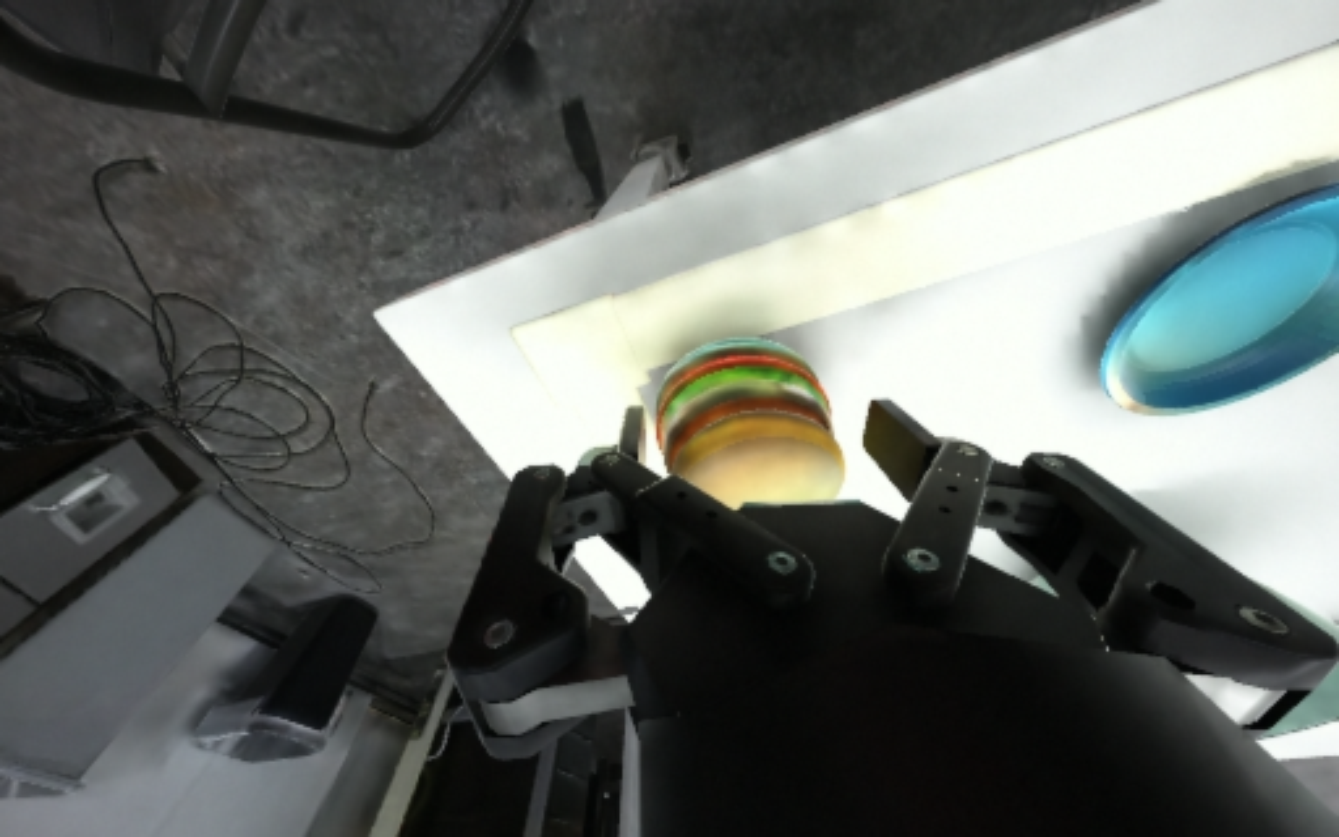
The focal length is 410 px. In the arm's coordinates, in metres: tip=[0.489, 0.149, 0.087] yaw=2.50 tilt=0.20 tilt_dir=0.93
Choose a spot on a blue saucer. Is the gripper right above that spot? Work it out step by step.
Blue saucer: at (1267, 268)
Spot straight below the gripper: (748, 405)
Gap right in the picture ≈ 0.198 m
Gap up in the picture ≈ 0.046 m
Picture right, in the arm's axes = (cos(yaw), sin(yaw)) = (cos(2.50), sin(2.50)) = (-0.801, 0.598)
Picture up, in the arm's axes = (-sin(yaw), cos(yaw)) = (-0.598, -0.801)
Move = gap right · picture right + gap up · picture up = 0.198 · (-0.801, 0.598) + 0.046 · (-0.598, -0.801) = (-0.186, 0.082) m
New position = tip + move = (0.489, 0.149) + (-0.186, 0.082) = (0.303, 0.231) m
Length of the move = √((-0.186)² + 0.082²) = 0.203 m
Lined up (within 0.02 m)? 0.203 ≥ 0.02, so no
